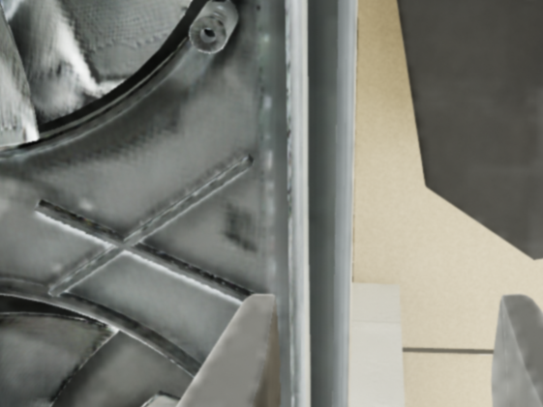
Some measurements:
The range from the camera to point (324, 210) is 154 millimetres.
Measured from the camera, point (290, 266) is 147 millimetres away.
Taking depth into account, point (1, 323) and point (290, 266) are 44 millimetres apart.
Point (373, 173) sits 939 millimetres from the camera.
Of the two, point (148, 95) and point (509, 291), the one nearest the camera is point (148, 95).
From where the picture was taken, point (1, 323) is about 159 millimetres away.
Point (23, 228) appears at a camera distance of 158 millimetres.
